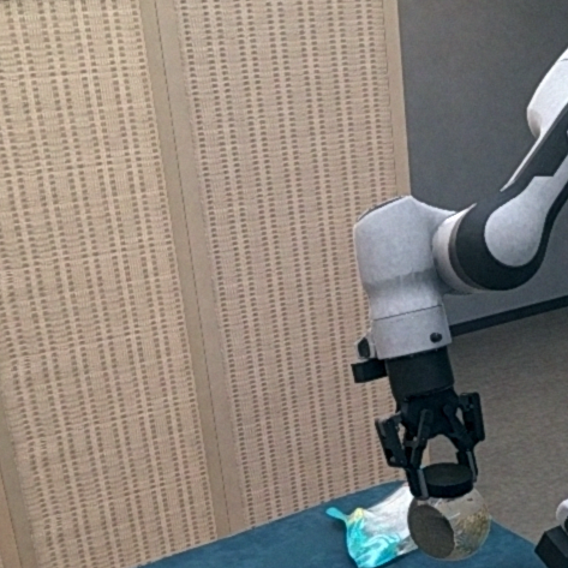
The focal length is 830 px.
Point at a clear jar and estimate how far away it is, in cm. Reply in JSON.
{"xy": [450, 530], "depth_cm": 94.9}
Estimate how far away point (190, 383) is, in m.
1.71
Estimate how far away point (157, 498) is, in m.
1.73
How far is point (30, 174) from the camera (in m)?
1.50
